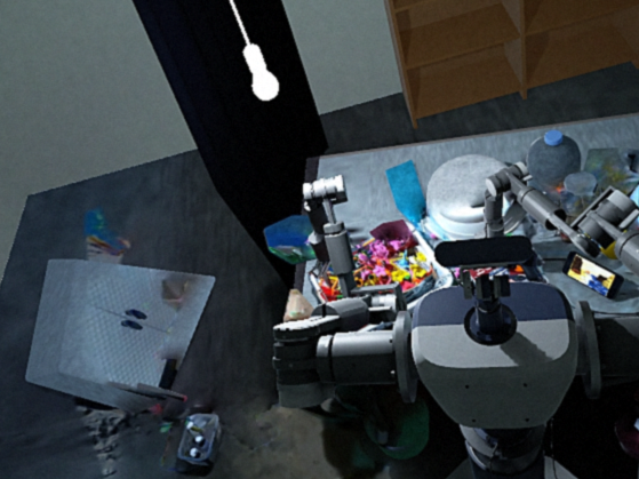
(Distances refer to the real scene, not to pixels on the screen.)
* **direct distance the point at (302, 226)–the point at (505, 242):** 4.1 feet
* **the point at (222, 4) ↔ the point at (548, 346) distance:** 5.4 feet
* **foreground pick, the point at (189, 432) vs the point at (471, 398):** the point at (471, 398)
* **nearer the camera, the point at (548, 346) or the point at (302, 226):** the point at (548, 346)
* **the point at (406, 217) depth value:** 7.1 feet
